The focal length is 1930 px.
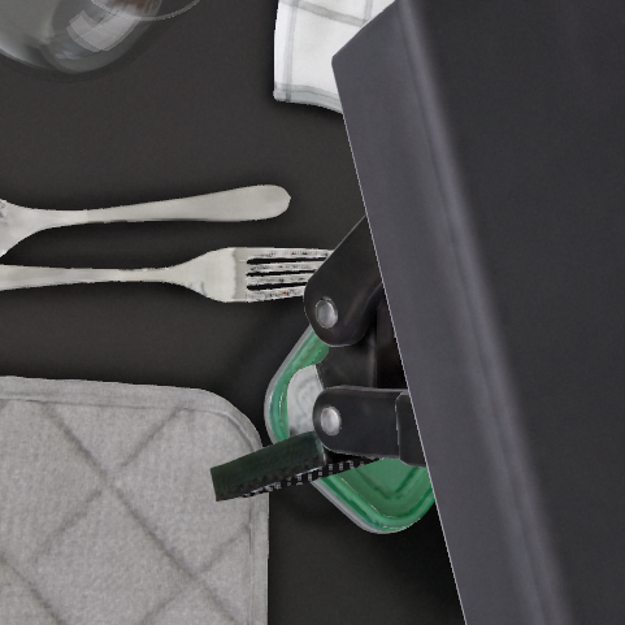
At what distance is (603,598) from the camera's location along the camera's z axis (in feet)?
0.600

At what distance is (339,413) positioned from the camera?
0.338 metres

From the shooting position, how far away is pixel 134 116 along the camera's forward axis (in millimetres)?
789

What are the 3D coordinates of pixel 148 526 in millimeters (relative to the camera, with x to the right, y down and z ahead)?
(-66, 86, 775)

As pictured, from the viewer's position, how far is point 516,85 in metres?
0.190

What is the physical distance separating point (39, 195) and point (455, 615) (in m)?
0.263

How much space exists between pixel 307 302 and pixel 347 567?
499mm

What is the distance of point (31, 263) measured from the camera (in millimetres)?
764

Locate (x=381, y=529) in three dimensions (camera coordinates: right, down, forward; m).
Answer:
(0.029, 0.090, 0.799)

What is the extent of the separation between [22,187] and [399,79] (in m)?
0.585

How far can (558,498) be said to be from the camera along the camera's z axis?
183 mm

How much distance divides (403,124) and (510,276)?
1.9 centimetres

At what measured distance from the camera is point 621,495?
18.6cm

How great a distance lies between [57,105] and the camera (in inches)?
30.42

